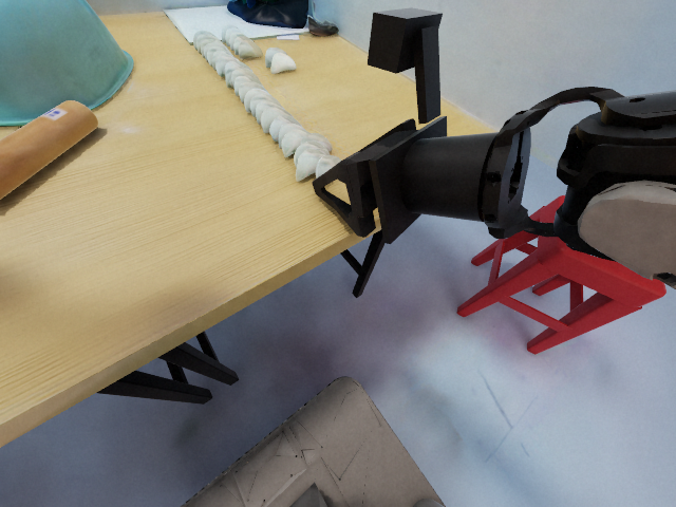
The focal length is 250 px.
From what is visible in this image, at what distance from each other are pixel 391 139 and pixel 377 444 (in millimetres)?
616

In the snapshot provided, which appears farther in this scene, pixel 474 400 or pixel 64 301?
pixel 474 400

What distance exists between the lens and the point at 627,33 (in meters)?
0.250

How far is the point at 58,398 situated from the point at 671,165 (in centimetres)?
32.5

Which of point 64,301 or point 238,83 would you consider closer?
point 64,301

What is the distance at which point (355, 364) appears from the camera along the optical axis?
86.3 centimetres

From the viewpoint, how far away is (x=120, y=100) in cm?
32.0

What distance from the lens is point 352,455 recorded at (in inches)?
20.78

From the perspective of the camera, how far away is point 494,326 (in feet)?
3.262

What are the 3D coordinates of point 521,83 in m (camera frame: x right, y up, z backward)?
(0.247, 0.228, -0.334)

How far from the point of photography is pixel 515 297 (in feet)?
3.543

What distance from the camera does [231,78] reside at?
34.8cm

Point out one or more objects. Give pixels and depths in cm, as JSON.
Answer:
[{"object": "brown wooden rolling pin", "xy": [15, 156], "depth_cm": 21.7}, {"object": "folded dumpling", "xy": [308, 164], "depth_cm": 26.7}, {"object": "red stool", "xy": [540, 270], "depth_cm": 70.5}]

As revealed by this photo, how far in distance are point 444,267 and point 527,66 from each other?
0.894 meters

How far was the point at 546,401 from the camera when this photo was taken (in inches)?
33.93

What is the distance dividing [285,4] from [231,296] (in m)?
0.633

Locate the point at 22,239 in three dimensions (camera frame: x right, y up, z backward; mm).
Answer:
(-257, 12, -202)

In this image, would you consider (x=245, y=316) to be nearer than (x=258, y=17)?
No
